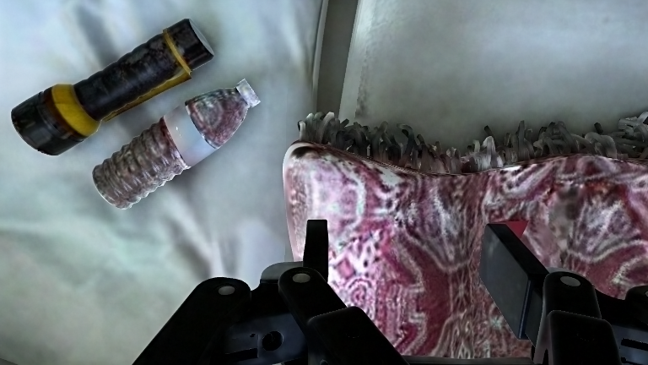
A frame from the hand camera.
Input: Hey, which is nearer the camera, the spot at pixel x=427, y=297 or the spot at pixel x=170, y=166?
Options: the spot at pixel x=170, y=166 | the spot at pixel x=427, y=297
Output: the spot at pixel x=427, y=297
Input: Looking at this photo, what's the depth of the clear plastic bottle at x=121, y=184?
Options: 963 mm | 484 mm
Output: 484 mm
Input: Find the real distance, not the image one, between the clear plastic bottle at x=121, y=184 and the spot at pixel x=427, y=297.
Options: 194 mm | 327 mm
Output: 327 mm
Input: At what distance from the camera does the spot at pixel x=634, y=196 appear?
Options: 415 mm | 667 mm | 259 mm | 1070 mm
Output: 415 mm
Input: Next, the distance between the spot at pixel x=170, y=166 and the spot at pixel x=634, y=196.
Options: 284 mm | 115 mm | 446 mm | 181 mm
Output: 446 mm
Input: what is distance between the spot at pixel x=606, y=153 and the spot at pixel x=476, y=288
Options: 180 mm | 369 mm
Output: 180 mm
